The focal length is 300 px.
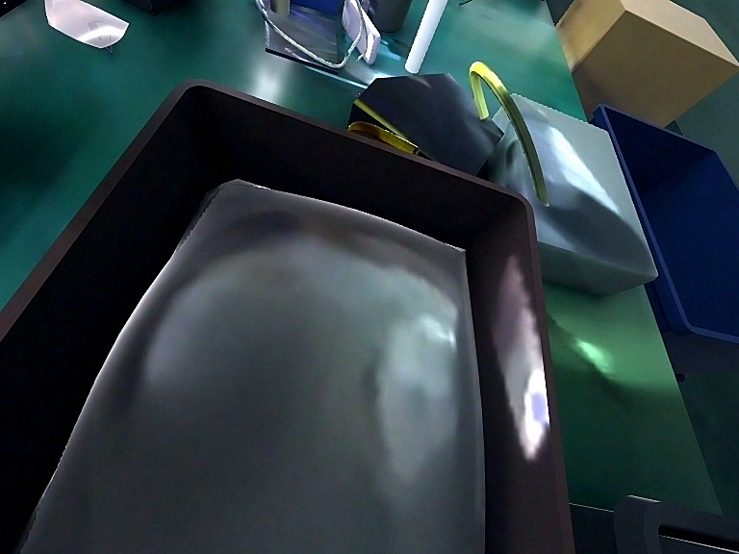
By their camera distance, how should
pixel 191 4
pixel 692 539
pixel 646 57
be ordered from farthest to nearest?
pixel 646 57
pixel 191 4
pixel 692 539

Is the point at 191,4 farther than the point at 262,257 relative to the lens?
Yes

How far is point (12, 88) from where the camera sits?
0.35 m

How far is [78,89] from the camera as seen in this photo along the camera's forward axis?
374 millimetres

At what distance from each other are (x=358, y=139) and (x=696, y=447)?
58.8 cm

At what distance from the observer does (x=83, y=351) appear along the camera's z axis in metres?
0.19

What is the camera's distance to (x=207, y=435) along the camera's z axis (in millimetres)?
153

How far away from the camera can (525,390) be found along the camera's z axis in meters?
0.23

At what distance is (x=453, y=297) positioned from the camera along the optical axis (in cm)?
24.9

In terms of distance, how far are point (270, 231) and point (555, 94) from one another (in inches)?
32.45

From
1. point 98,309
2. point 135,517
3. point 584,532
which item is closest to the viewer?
point 135,517

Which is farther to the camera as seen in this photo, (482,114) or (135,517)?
(482,114)

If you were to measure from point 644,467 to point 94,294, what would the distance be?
589mm

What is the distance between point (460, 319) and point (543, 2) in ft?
4.15

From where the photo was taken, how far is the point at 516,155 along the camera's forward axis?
45.1 cm

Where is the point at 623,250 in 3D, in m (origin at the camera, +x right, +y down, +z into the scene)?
(0.343, -0.036, 0.411)

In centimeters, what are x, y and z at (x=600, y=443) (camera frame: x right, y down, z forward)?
(28.4, 20.5, 37.2)

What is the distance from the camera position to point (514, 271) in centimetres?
27.5

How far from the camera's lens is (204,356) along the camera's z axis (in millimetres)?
150

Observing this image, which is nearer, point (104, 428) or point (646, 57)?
point (104, 428)

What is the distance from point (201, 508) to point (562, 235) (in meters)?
0.44

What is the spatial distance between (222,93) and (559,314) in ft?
1.58

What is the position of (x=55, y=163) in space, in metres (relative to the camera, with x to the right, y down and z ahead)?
(-0.340, -0.122, 0.329)
